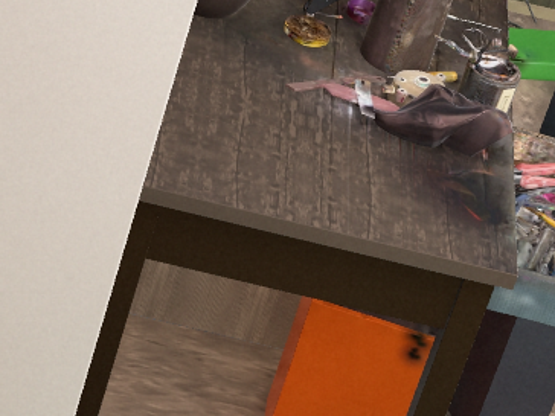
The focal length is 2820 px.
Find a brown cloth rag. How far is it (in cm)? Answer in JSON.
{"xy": [465, 131], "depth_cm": 412.8}
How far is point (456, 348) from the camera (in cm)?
398.9
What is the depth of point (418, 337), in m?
4.595
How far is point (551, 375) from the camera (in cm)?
492.8
